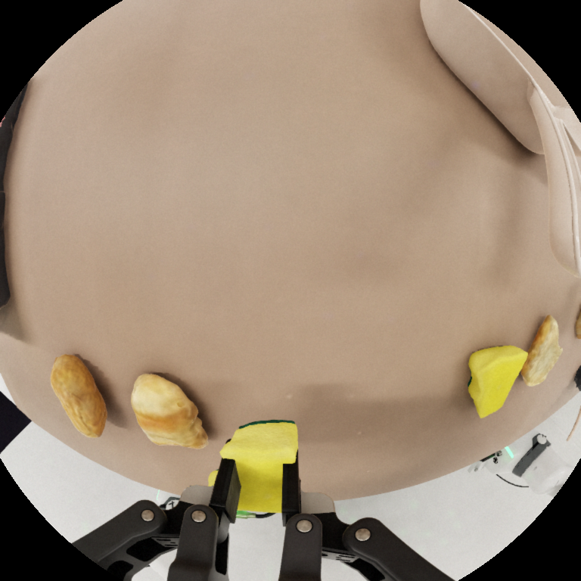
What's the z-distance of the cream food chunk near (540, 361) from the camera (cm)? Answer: 13.6
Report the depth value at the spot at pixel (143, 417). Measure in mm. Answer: 127
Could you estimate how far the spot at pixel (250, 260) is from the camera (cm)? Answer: 13.1
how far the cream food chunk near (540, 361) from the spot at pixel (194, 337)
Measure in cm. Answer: 34.2
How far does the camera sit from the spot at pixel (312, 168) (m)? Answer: 0.118
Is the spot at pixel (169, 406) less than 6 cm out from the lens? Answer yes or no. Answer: No
